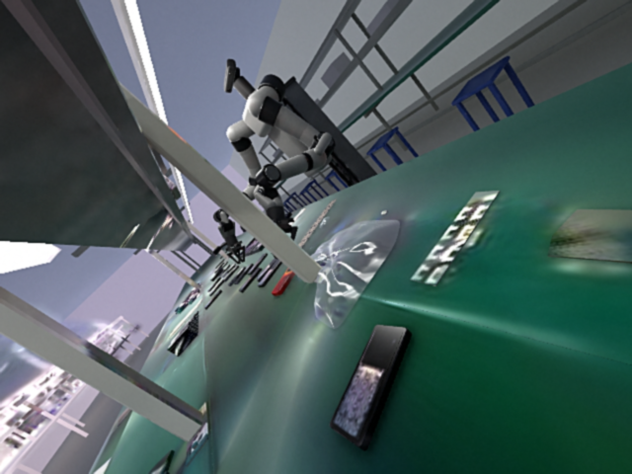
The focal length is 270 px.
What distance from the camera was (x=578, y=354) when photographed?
0.189 meters

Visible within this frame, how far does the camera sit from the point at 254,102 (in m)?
0.938

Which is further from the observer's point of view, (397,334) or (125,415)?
(125,415)

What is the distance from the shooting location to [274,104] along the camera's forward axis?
948 mm

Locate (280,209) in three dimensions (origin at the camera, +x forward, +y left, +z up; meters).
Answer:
(0.809, 0.104, 0.081)

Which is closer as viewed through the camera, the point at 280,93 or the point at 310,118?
the point at 280,93

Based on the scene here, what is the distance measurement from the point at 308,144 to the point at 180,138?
54.8 centimetres

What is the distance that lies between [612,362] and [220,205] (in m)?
0.581

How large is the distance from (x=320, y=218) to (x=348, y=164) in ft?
1.293

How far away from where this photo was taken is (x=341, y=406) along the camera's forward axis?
294 mm

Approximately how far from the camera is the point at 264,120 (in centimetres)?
97.7

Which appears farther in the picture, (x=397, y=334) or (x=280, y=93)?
(x=280, y=93)

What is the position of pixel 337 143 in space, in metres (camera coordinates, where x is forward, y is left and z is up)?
(1.250, -0.098, 0.429)

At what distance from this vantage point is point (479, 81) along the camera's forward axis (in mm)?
1845

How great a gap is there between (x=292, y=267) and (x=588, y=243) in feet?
1.558

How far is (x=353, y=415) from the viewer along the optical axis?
0.901ft

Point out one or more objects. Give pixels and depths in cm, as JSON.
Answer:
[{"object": "crumpled clear film", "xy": [355, 260], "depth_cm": 50.5}, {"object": "black phone", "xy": [364, 413], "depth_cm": 26.6}, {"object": "rectangular post", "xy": [185, 162], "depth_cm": 53.5}, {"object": "sticker strip", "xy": [470, 216], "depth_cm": 37.7}]

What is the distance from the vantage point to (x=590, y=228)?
242mm
